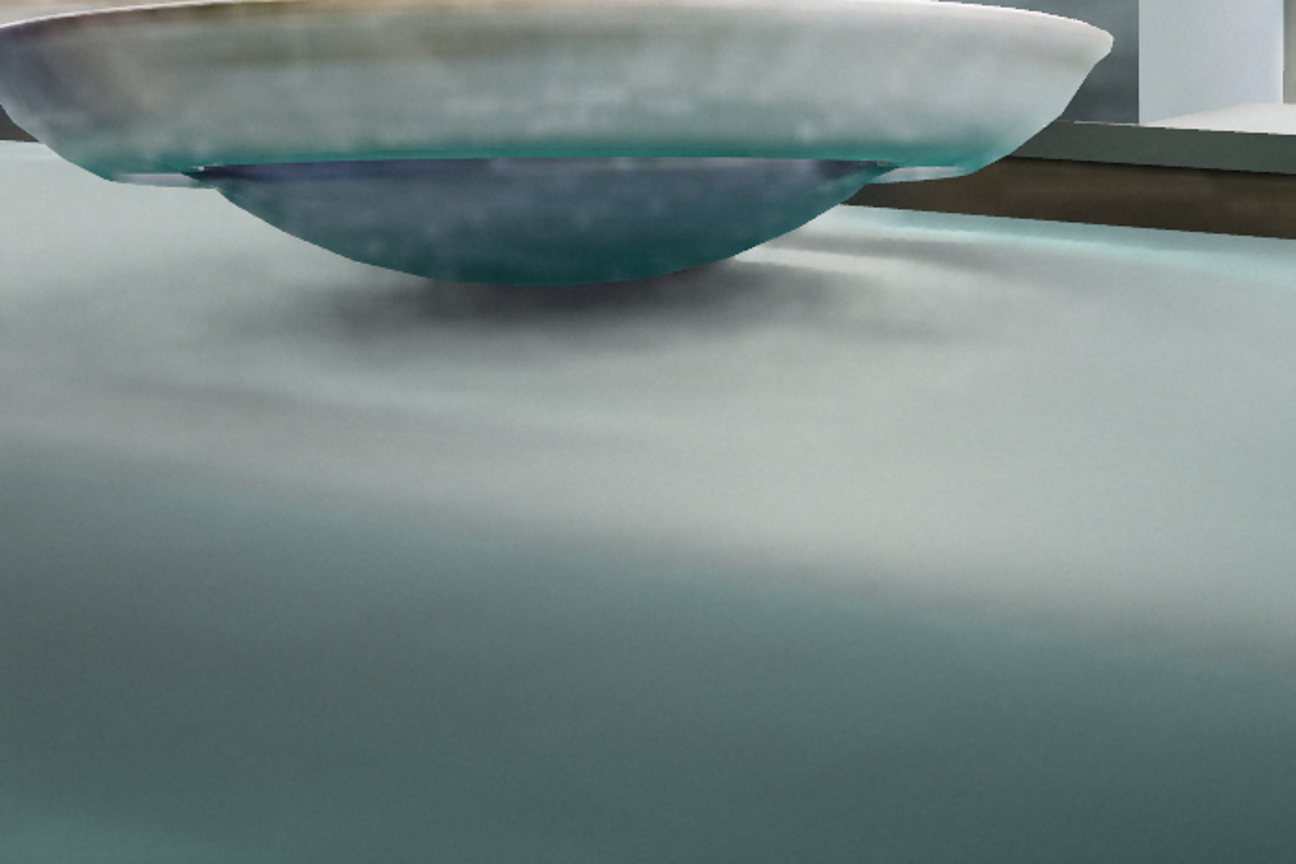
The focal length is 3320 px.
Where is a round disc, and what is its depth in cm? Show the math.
Position in the image: (548, 137)
Opposite edges: (37, 138), (1028, 138)
Span in pixels = 1028 - 37 = 991 px
True span ≈ 11.2 cm
Depth = focal length × true span / span in pixels = 3320 × 11.2 / 991 = 37.5 cm
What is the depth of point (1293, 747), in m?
0.217
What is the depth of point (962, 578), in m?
0.263
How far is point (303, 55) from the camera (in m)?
0.338
